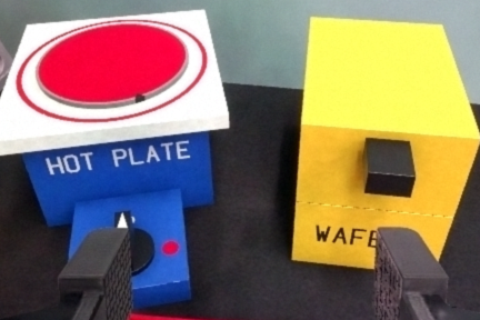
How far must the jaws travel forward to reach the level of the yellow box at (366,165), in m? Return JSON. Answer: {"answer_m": 0.165}
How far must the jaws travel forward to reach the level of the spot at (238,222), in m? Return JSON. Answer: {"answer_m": 0.262}
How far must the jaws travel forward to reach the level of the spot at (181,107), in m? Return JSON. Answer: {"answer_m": 0.235}
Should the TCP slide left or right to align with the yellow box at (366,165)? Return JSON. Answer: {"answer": "right"}
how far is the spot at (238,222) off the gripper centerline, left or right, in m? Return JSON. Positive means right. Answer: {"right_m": -0.011}
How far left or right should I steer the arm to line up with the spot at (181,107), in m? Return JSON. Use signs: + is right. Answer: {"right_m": -0.047}
